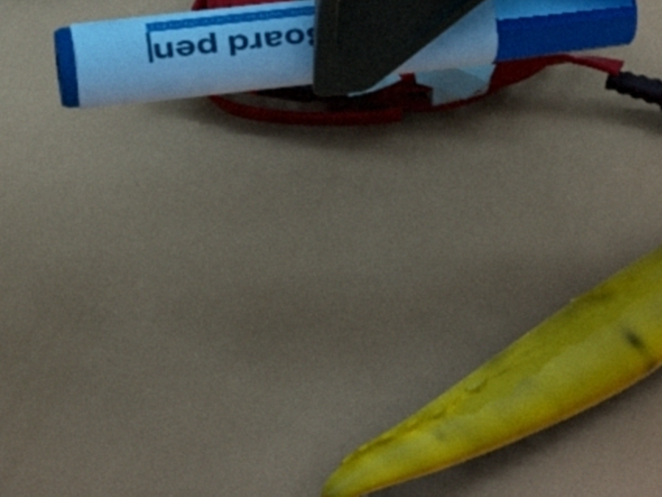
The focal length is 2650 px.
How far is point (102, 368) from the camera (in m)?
0.58
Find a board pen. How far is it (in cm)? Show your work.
Pixel: (106, 74)
Edge pixels: (183, 12), (191, 96)
Span in pixels = sqrt((191 - 183)^2 + (96 - 12)^2) = 84 px
Real span: about 1.8 cm
Distance from the camera = focal length * real span / span in pixels = 2650 * 1.8 / 84 = 56.8 cm
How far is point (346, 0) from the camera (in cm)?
55.0
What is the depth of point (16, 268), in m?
0.60
